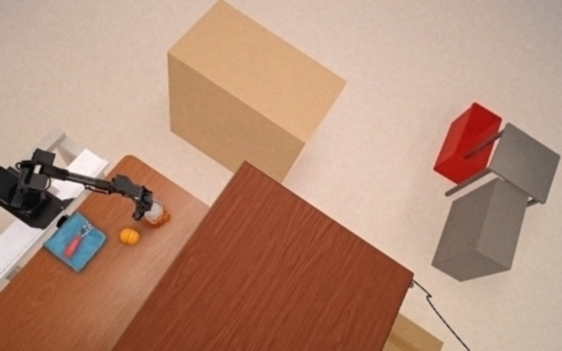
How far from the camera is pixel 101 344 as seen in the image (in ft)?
4.433

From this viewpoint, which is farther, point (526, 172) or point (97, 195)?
point (526, 172)

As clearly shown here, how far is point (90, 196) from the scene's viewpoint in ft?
4.963

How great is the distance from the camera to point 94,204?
1504 mm

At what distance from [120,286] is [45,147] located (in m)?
0.577

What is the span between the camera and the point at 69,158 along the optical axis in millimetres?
1732

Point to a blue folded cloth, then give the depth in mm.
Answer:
(68,233), 1439 mm

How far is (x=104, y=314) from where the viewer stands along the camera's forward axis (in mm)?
1384

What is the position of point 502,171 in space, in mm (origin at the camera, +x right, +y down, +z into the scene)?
(1175, -21, 2278)

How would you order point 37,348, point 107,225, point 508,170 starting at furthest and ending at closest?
point 508,170
point 107,225
point 37,348

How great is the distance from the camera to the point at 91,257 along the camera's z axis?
1439 millimetres

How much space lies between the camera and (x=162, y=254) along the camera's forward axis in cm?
149.2

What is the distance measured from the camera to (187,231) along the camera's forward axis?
1.540 m

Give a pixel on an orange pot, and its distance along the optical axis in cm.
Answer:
(167, 218), 153.5 cm

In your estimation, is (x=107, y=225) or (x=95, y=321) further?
(x=107, y=225)

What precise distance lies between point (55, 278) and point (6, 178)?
0.366 m

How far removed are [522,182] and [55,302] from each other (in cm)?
222.9

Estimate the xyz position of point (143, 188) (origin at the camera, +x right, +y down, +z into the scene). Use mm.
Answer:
(-400, 37, 1252)

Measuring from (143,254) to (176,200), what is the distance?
0.225 m
